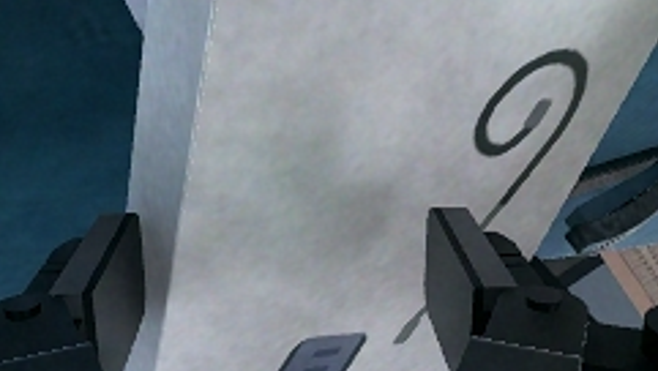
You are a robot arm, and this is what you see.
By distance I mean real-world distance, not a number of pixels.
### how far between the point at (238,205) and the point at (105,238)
2.4 cm

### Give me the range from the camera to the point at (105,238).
13.6 cm

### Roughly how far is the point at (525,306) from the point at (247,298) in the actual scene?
6.7 cm

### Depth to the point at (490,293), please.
12.0 cm

